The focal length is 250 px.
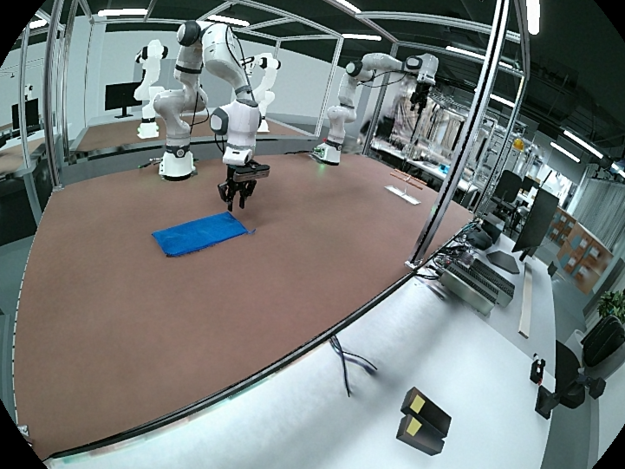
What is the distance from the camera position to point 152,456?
0.23 metres

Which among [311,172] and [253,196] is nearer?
[253,196]

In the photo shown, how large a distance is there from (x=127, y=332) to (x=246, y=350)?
0.27 metres

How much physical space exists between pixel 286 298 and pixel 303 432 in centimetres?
32.9

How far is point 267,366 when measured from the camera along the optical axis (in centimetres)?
44.5

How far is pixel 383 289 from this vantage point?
2.317 feet

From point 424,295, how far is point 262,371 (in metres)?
0.56

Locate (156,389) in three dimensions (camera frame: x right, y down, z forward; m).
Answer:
(-0.289, 0.284, 0.330)

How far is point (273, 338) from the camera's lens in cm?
50.1

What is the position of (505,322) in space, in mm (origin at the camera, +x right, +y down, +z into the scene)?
(709, 329, 677)

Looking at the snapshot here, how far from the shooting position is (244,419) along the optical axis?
1.141ft

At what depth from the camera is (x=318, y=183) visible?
4.360ft

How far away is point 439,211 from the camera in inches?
28.31

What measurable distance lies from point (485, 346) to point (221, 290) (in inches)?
30.96

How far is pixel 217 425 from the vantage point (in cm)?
32.3

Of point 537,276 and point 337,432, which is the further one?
point 537,276

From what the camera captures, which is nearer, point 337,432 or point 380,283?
point 337,432
